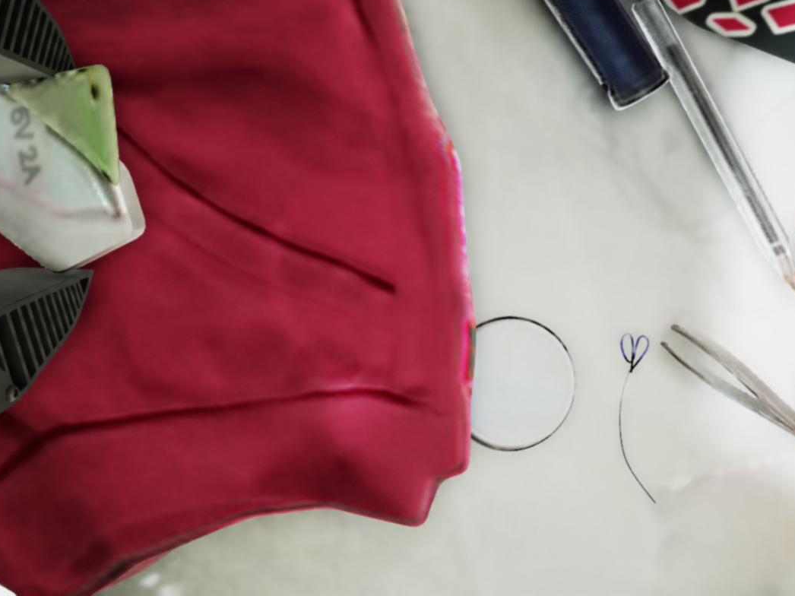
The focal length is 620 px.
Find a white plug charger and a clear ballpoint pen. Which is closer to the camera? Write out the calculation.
White plug charger: pixel (32, 158), depth ~ 16.6 cm
Clear ballpoint pen: pixel (646, 11), depth ~ 23.3 cm
Depths: 16.6 < 23.3
Closer: white plug charger
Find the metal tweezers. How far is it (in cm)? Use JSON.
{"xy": [772, 405], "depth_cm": 24.0}
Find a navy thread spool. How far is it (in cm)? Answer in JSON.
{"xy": [590, 15], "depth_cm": 22.0}
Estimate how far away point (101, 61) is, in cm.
19.9
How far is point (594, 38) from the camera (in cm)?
22.2
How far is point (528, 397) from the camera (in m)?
0.241
